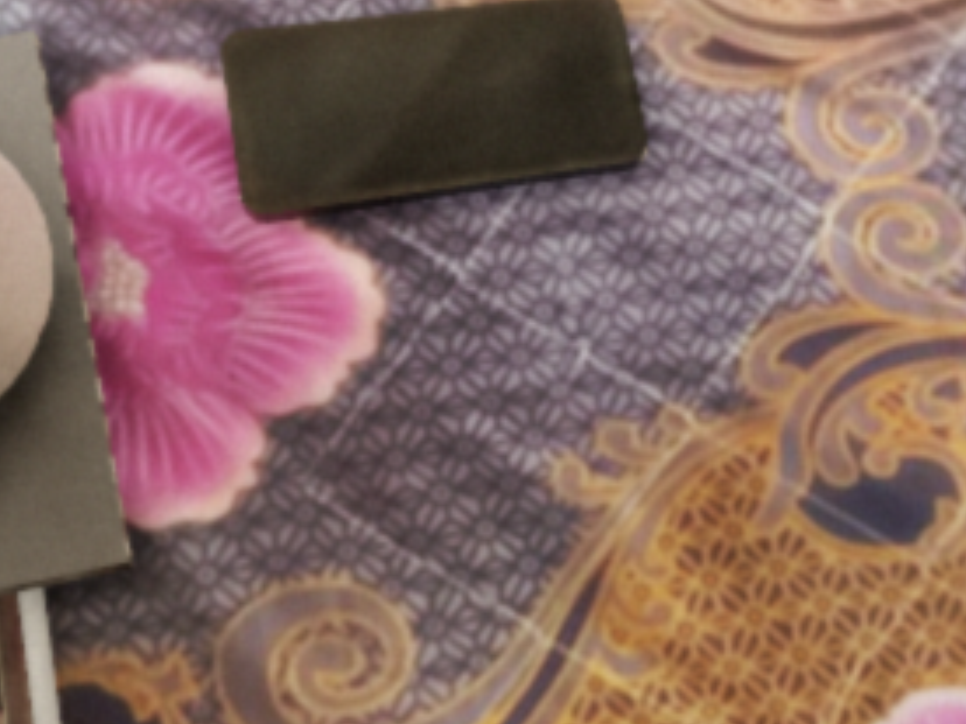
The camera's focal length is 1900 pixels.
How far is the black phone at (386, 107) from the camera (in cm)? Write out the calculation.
Real size ≈ 17.1 cm
Edge pixels: (231, 129), (633, 74)
Size in the image = √((633 − 231)² + (129 − 74)²) = 406 px
Distance from the camera = focal length × real size ÷ size in the image = 1900 × 17.1 ÷ 406 = 80.0 cm
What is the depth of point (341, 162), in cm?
78.8
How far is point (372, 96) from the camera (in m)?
0.80
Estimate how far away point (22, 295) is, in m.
0.72
